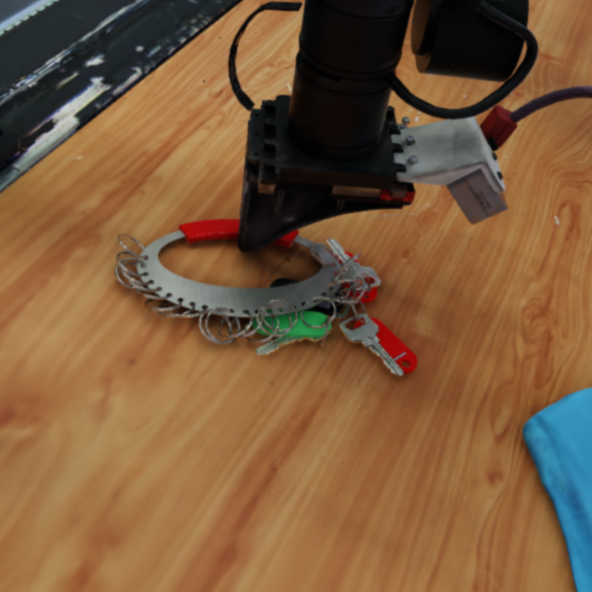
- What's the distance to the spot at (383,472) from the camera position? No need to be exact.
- 48 cm
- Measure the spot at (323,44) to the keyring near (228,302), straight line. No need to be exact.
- 17 cm
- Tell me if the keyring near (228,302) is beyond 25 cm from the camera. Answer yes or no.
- yes
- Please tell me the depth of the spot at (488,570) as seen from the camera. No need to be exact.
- 45 cm
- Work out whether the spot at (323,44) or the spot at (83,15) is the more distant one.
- the spot at (83,15)
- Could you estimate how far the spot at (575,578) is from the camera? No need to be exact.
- 45 cm
